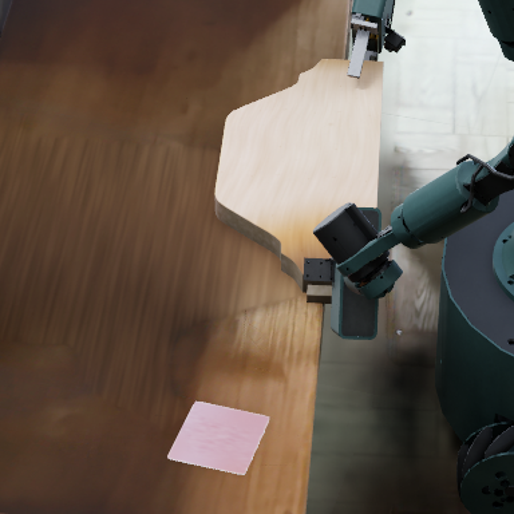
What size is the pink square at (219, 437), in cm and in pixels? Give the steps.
Physical size ≈ 9.1 cm
Edges: (180, 429), (258, 446)
Size in pixels = √((258 − 180)² + (446 − 429)²) = 80 px
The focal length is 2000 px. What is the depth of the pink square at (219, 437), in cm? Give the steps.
Distance from the camera = focal length × physical size / size in pixels = 2000 × 9.1 / 80 = 227.5 cm
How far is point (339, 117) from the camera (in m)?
2.695
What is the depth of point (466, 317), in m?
2.599
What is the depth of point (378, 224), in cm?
233.0
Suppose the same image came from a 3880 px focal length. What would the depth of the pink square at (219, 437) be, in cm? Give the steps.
Distance from the camera = focal length × physical size / size in pixels = 3880 × 9.1 / 80 = 441.4 cm
